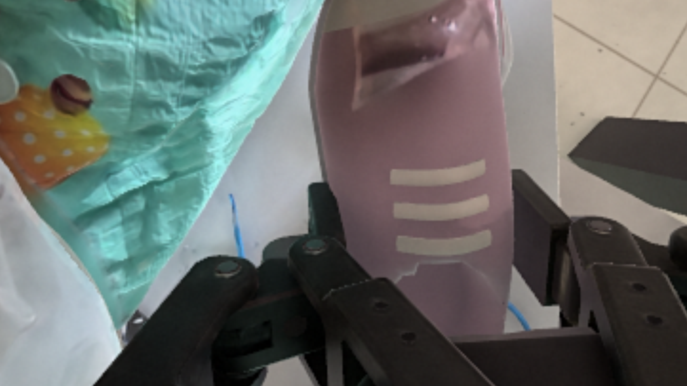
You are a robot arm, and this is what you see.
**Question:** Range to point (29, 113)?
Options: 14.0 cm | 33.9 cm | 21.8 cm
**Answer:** 21.8 cm

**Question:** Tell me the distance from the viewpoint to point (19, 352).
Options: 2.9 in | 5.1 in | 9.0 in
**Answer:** 9.0 in

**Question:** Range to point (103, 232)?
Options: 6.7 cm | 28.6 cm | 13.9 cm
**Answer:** 28.6 cm

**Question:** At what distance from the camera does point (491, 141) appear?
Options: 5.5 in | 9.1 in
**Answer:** 5.5 in

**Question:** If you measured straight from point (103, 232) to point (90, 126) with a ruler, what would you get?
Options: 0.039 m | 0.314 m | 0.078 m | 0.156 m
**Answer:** 0.078 m

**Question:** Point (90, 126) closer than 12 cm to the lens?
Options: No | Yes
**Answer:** No

